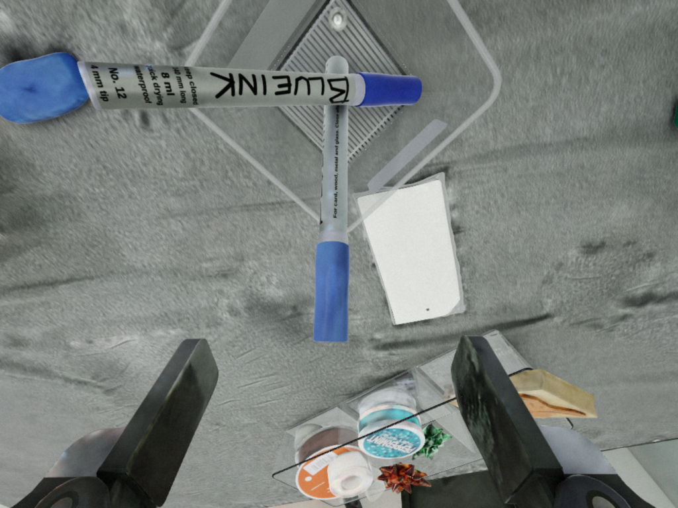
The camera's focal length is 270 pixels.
Query: How far sideways must you move the gripper to be aligned with the blue ink marker at 244,84? Round it. Say it as you would aloud.
Result: Left by four centimetres
Query: How far sideways must you move the gripper to be aligned with the white flat rectangle at 416,254? Round it. Say it as you would aloud.
Result: Right by seven centimetres
Query: How far sideways must you move the gripper to be aligned with the spot at 477,225? Round it. Say it as you would aloud.
Result: Right by twelve centimetres
Query: How far sideways must you move the gripper to be aligned with the spot at 124,253? Round it. Say it as you would aloud.
Result: Left by nineteen centimetres
